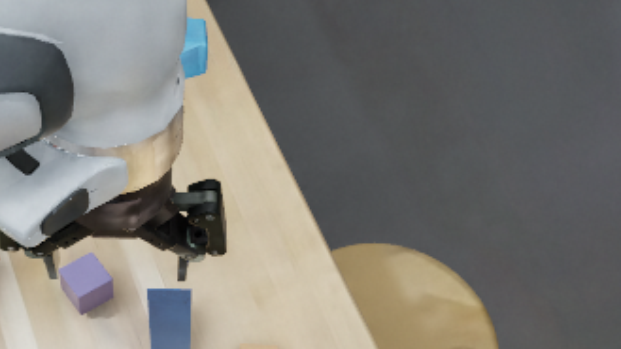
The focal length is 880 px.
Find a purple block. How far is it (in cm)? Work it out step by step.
Position in the image: (87, 283)
Opposite edges: (73, 261), (100, 305)
Span in pixels = sqrt((100 - 73)^2 + (305 - 261)^2) = 52 px
Actual span ≈ 5.1 cm
Depth = focal length * actual span / span in pixels = 880 * 5.1 / 52 = 86.3 cm
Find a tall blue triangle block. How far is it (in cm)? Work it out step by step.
Position in the image: (163, 310)
Opposite edges: (149, 328), (190, 328)
Span in pixels = 190 - 149 = 41 px
Actual span ≈ 3.6 cm
Depth = focal length * actual span / span in pixels = 880 * 3.6 / 41 = 77.3 cm
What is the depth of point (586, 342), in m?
2.14
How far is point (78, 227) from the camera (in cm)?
56.9
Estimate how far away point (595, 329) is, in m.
2.16
